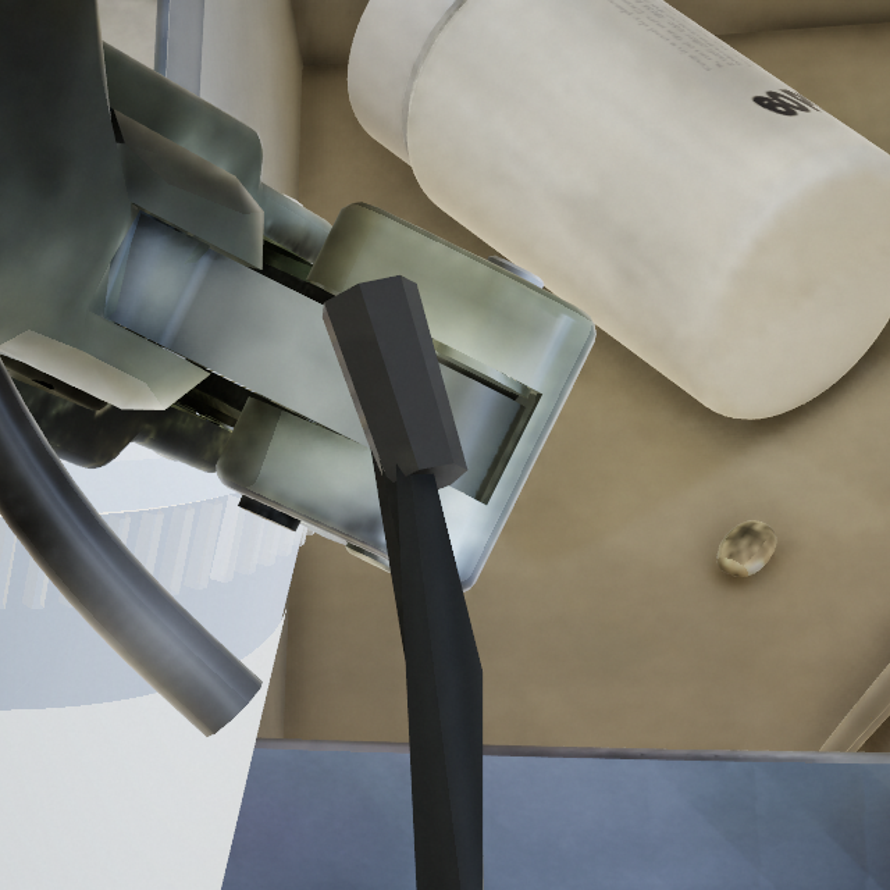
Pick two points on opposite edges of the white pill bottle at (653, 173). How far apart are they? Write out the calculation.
True size ≈ 8.9 cm
Edges: (446, 20), (876, 338)
Size in pixels = √((876 - 446)² + (338 - 20)²) = 535 px
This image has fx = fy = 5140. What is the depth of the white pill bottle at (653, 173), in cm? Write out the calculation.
Distance = focal length · true size / size in pixels = 5140 · 8.9 / 535 = 85.5 cm
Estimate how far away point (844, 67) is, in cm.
91.1
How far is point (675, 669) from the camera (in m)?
0.812
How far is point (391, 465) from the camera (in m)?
0.352
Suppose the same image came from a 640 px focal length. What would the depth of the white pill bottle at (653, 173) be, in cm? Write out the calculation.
Distance = focal length · true size / size in pixels = 640 · 8.9 / 535 = 10.6 cm
